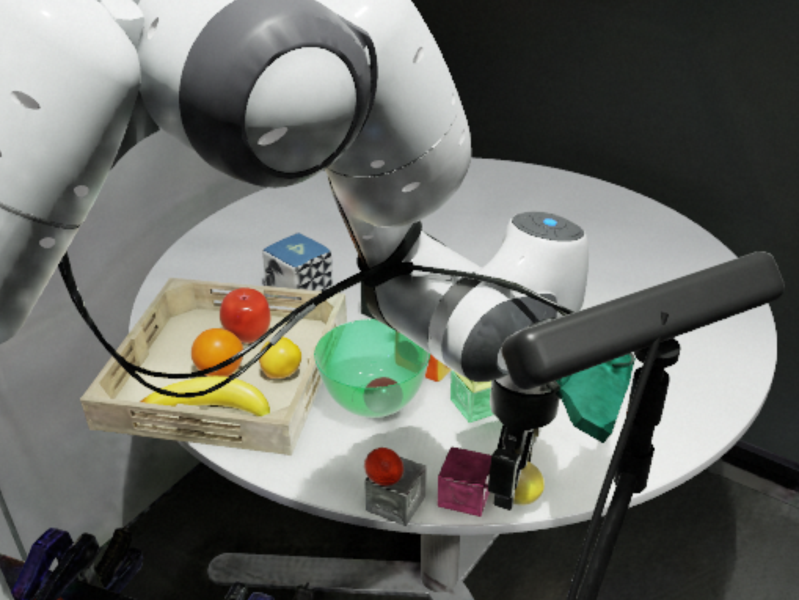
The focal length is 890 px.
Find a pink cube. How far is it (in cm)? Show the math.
Position in the image: (459, 471)
Opposite edges: (457, 512), (471, 450)
Size in the image = √((471 - 457)² + (512 - 450)²) = 64 px
Real size ≈ 7.4 cm
Distance = focal length · real size / size in the image = 890 · 7.4 / 64 = 102.9 cm
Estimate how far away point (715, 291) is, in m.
0.487
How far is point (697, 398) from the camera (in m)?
1.214
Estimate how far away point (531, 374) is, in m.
0.448
